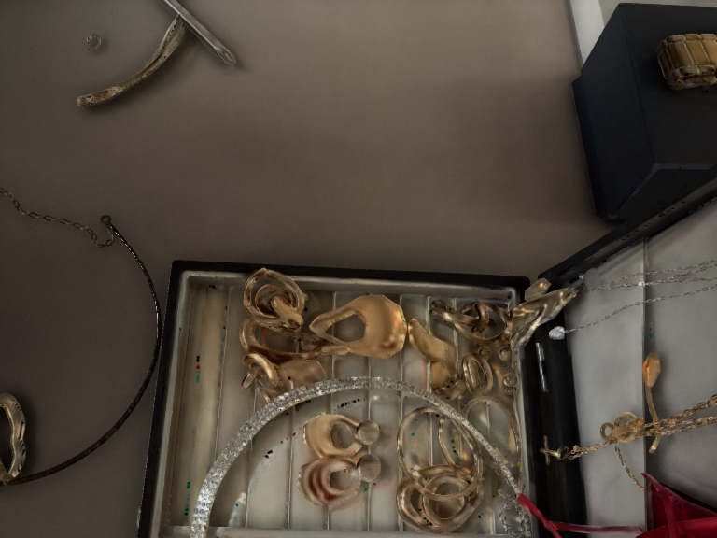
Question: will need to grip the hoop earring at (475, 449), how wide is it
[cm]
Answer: About 3.8 cm.

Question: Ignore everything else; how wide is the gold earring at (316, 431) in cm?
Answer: About 1.6 cm.

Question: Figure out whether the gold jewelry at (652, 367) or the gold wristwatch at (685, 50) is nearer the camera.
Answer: The gold jewelry.

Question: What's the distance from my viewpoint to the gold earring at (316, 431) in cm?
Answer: About 29.3 cm.

